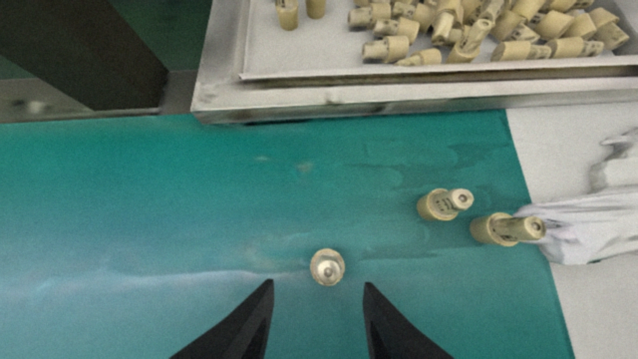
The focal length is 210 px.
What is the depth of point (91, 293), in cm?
14.8
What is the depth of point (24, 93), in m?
0.200
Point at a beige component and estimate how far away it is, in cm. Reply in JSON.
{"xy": [402, 26], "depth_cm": 18.9}
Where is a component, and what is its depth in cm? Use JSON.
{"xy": [426, 206], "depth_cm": 14.6}
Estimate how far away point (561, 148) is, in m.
0.176
